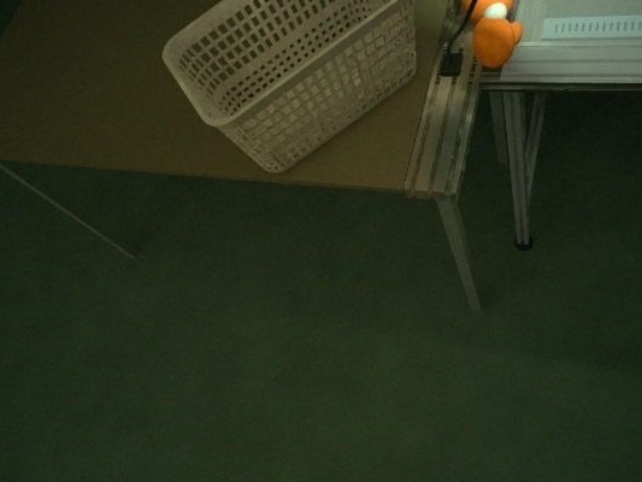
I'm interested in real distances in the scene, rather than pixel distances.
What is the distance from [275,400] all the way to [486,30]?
1.186 meters

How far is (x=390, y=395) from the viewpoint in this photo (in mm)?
1697

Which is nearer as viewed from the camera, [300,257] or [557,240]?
[557,240]

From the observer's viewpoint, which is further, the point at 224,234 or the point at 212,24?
the point at 224,234

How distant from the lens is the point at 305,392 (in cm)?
177.8

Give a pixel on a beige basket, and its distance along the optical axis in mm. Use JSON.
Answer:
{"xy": [342, 84], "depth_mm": 1046}

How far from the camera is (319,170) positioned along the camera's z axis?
1.127 meters

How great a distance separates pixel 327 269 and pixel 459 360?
49.7cm

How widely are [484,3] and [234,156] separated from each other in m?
0.536

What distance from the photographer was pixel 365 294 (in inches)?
72.78

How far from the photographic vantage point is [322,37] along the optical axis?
1.222 meters

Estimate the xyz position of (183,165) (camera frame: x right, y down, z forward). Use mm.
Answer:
(-279, -153, 1239)

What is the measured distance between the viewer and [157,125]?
4.306 ft

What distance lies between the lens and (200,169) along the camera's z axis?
1221mm

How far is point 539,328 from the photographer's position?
1.649m

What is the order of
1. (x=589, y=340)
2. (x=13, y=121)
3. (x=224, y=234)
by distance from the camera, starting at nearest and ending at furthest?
1. (x=13, y=121)
2. (x=589, y=340)
3. (x=224, y=234)

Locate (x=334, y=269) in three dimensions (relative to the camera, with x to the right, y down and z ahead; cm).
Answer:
(4.1, 8.9, 191.8)

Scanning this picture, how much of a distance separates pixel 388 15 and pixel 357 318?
1.037 meters
